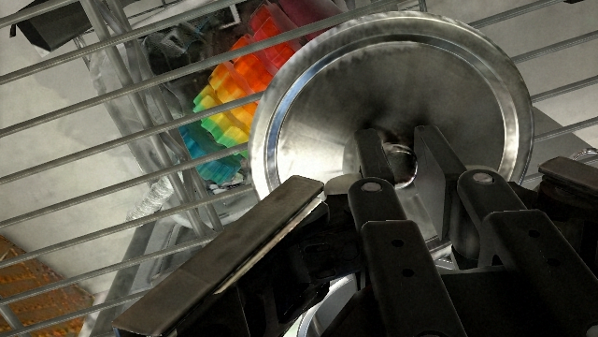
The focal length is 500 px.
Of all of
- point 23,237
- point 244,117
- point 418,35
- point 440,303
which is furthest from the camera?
point 23,237

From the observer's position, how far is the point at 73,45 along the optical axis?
2.974 ft

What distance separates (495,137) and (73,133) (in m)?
0.96

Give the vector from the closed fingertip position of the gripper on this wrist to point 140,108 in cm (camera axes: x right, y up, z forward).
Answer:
(-10.0, 2.1, 4.3)

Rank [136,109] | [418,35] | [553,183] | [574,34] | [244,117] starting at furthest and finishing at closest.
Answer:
1. [574,34]
2. [244,117]
3. [136,109]
4. [418,35]
5. [553,183]

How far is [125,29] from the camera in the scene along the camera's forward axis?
217mm

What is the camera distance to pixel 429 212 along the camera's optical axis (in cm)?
15.5

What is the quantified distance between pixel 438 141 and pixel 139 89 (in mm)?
124

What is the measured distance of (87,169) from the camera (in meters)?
1.02

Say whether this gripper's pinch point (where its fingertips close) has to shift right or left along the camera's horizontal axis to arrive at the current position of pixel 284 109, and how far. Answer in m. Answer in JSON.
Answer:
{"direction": "left", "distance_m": 0.037}

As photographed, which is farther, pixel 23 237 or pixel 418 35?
pixel 23 237

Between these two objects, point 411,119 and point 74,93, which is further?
point 74,93

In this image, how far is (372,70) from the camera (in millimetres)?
161

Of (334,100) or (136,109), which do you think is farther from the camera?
(136,109)

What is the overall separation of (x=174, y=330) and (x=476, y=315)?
5.3 centimetres

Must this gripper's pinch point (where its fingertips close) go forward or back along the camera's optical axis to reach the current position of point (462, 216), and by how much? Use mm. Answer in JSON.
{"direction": "back", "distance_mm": 42}

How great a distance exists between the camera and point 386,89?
0.535 ft

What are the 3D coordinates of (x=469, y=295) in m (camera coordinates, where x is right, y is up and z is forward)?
(0.032, -0.024, 0.093)

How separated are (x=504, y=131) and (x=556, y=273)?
9.5cm

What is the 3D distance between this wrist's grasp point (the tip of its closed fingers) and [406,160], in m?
0.008

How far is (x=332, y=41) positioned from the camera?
154mm

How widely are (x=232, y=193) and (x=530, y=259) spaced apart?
0.16m

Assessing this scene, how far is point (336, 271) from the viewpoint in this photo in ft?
0.41

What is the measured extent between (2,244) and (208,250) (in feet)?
3.75

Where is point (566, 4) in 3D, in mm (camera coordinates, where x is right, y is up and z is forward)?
(494, 302, 920)

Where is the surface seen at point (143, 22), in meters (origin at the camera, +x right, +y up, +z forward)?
(-0.197, 0.184, 0.632)

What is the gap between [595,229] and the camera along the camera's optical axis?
0.12m
